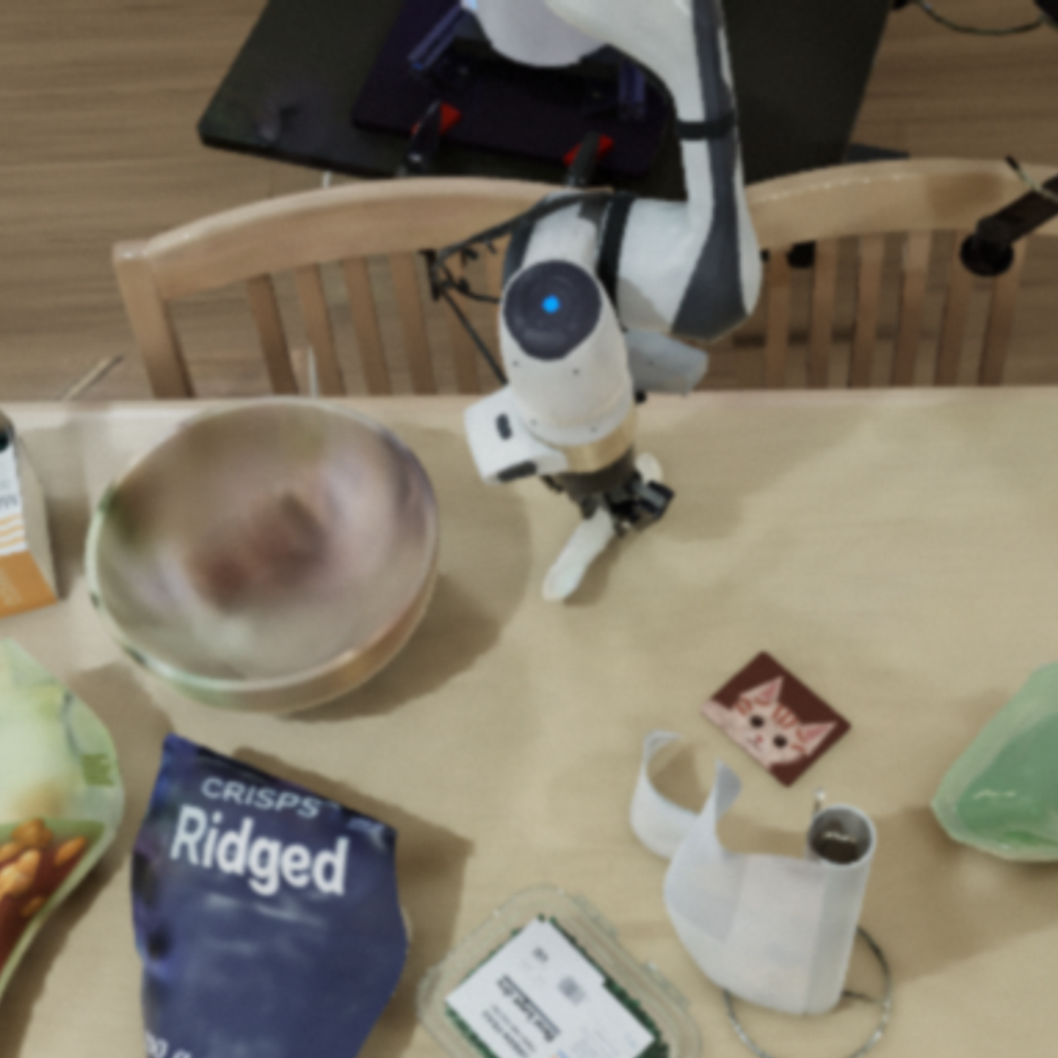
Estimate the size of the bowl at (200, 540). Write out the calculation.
Actual span: about 27.7 cm
Edges: (85, 553), (438, 553)
Span in pixels = 438 - 85 = 353 px
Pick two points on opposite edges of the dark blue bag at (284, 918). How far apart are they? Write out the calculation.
Actual span: about 20.5 cm
Edges: (133, 918), (408, 918)
Span in pixels = 408 - 133 = 275 px
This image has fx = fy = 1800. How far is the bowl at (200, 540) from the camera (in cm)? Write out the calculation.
Depth = focal length * actual span / span in pixels = 1800 * 27.7 / 353 = 141.2 cm
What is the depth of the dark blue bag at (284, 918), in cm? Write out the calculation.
Depth = focal length * actual span / span in pixels = 1800 * 20.5 / 275 = 134.2 cm
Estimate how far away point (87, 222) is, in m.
2.782
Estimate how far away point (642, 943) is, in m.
1.379
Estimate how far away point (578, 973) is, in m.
1.314
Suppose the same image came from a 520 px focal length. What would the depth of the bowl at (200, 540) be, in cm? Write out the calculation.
Depth = focal length * actual span / span in pixels = 520 * 27.7 / 353 = 40.8 cm
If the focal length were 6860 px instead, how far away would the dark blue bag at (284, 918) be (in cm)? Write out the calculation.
Depth = focal length * actual span / span in pixels = 6860 * 20.5 / 275 = 511.4 cm
